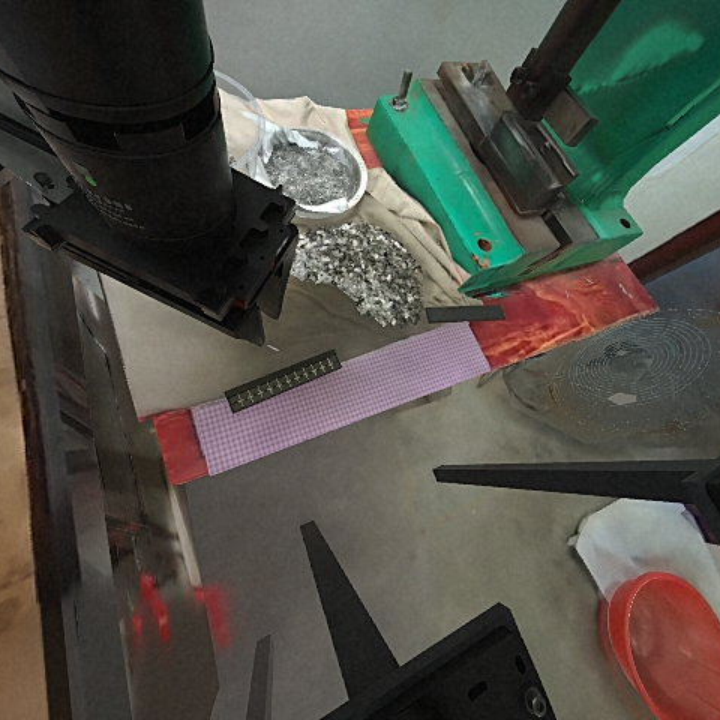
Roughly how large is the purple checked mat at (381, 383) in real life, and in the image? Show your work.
True size ~ 26.2 cm
Opposite edges: (202, 443), (481, 350)
Size in pixels = sqrt((481 - 202)**2 + (443 - 350)**2) = 294 px
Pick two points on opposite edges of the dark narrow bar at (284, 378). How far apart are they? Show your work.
True size ~ 9.3 cm
Opposite edges: (228, 403), (337, 357)
Size in pixels = sqrt((337 - 228)**2 + (403 - 357)**2) = 118 px
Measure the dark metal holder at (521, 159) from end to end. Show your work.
True size ~ 10.4 cm
Opposite edges: (498, 121), (559, 204)
Size in pixels = sqrt((559 - 498)**2 + (204 - 121)**2) = 103 px
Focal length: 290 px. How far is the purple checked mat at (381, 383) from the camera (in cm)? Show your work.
Depth = focal length * true size / size in pixels = 290 * 26.2 / 294 = 25.8 cm
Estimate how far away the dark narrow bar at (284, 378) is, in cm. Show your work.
Depth = focal length * true size / size in pixels = 290 * 9.3 / 118 = 22.9 cm
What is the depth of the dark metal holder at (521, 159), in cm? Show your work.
Depth = focal length * true size / size in pixels = 290 * 10.4 / 103 = 29.3 cm
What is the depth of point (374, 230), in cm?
31.0
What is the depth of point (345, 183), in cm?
32.0
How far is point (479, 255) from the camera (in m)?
0.275
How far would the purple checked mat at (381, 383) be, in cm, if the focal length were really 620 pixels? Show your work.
Depth = focal length * true size / size in pixels = 620 * 26.2 / 294 = 55.3 cm
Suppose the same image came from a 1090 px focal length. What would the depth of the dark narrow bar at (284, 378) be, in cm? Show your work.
Depth = focal length * true size / size in pixels = 1090 * 9.3 / 118 = 85.9 cm
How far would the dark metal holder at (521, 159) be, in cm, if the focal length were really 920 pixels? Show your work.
Depth = focal length * true size / size in pixels = 920 * 10.4 / 103 = 92.9 cm
